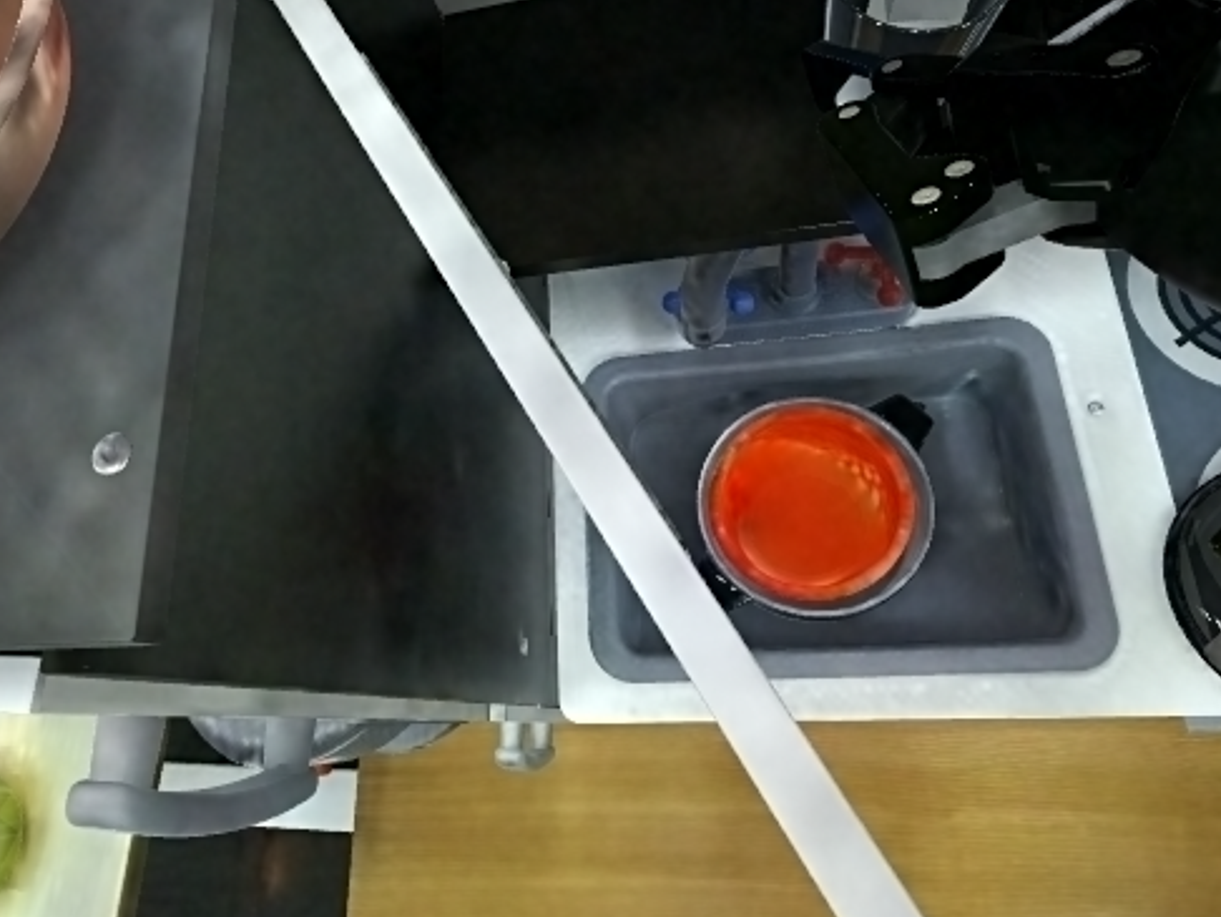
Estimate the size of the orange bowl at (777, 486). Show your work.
Real span ≈ 10.9 cm
Edges: (709, 503), (914, 503)
Span in the image = 914 - 709 = 205 px
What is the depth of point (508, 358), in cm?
14.8
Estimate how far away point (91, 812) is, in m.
0.192
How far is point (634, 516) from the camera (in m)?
0.134
